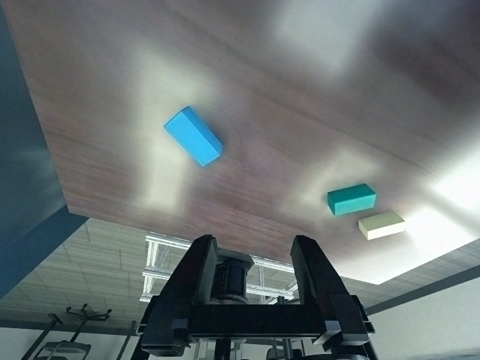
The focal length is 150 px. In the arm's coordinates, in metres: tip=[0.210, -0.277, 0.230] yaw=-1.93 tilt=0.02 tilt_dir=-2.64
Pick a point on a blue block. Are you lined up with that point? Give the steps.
Blue block: pixel (185, 132)
Where the gripper would land: (251, 155)
Offset right in the image ≈ -0.072 m
Offset up in the image ≈ 0.040 m
Image right, in the arm's axes = (cos(yaw), sin(yaw)) = (cos(-1.93), sin(-1.93)) = (-0.352, -0.936)
Image up, in the arm's axes = (-sin(yaw), cos(yaw)) = (0.936, -0.352)
Move = offset right * image right + offset up * image up = -0.072 * (-0.352, -0.936) + 0.040 * (0.936, -0.352) = (0.063, 0.053) m
New position = tip + move = (0.210, -0.277) + (0.063, 0.053) = (0.273, -0.224) m
Distance to move = sqrt(0.063^2 + 0.053^2) = 0.082 m
Lined up (within 0.02 m)? 0.082 >= 0.02, so no
